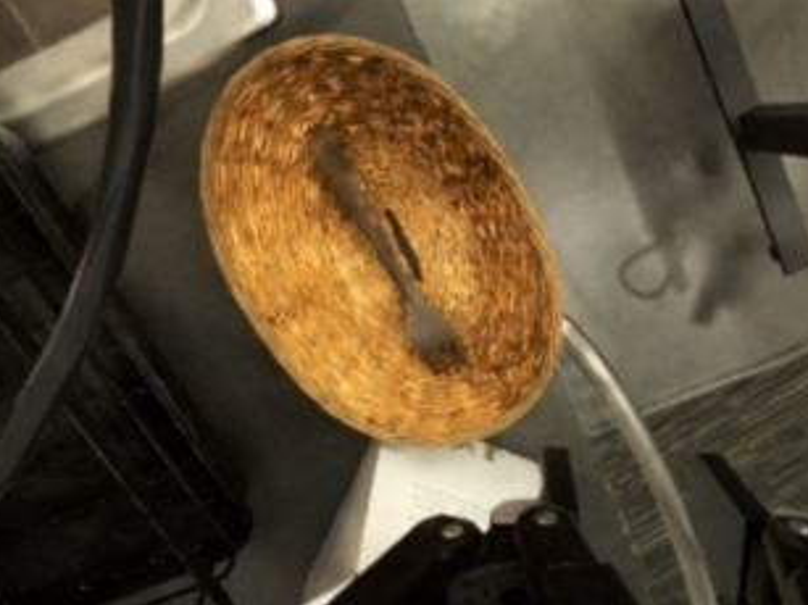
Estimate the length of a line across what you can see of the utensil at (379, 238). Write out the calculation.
Physical size: about 14.5 cm
Opposite edges: (318, 126), (441, 352)
Size in the image = sqrt((441 - 318)^2 + (352 - 126)^2) = 257 px
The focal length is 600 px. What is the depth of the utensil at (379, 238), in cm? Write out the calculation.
Depth = focal length * physical size / size in the image = 600 * 14.5 / 257 = 33.9 cm
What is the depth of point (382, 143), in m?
0.343
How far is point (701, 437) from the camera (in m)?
1.437
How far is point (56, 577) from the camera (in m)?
0.429
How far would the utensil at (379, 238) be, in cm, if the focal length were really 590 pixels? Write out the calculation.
Depth = focal length * physical size / size in the image = 590 * 14.5 / 257 = 33.3 cm
